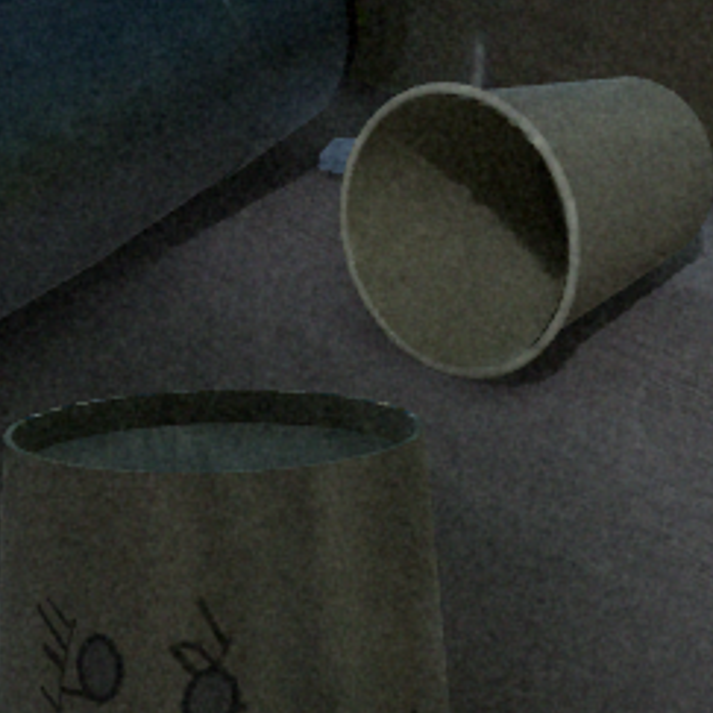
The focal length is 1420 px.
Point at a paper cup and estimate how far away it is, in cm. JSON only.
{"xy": [459, 186], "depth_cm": 39.4}
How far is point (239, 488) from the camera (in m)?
0.155
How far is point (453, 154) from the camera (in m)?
0.386
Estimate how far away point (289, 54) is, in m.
0.403
